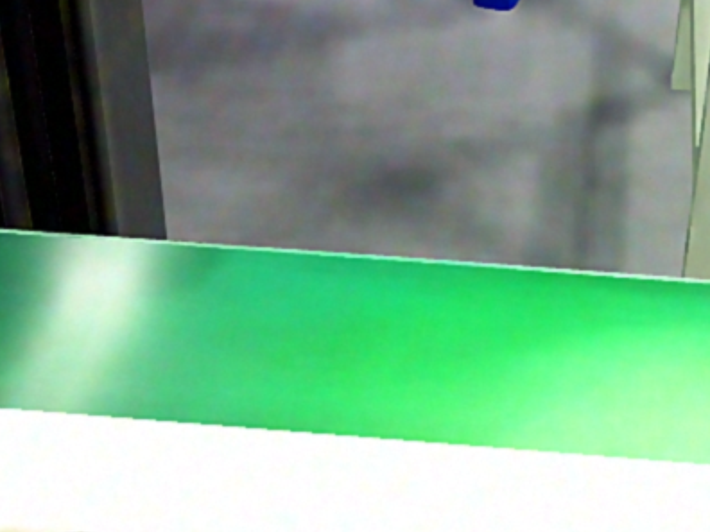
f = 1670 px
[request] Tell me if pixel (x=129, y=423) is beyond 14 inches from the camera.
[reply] no
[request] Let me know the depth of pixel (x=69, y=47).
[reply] 32.5 inches
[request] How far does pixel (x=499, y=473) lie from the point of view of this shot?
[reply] 8.7 inches
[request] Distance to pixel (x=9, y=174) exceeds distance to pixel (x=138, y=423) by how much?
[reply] 25.2 inches
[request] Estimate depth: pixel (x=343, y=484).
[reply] 8.7 inches
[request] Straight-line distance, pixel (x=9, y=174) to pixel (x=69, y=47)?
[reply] 3.3 inches
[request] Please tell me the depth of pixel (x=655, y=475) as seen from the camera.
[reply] 8.7 inches
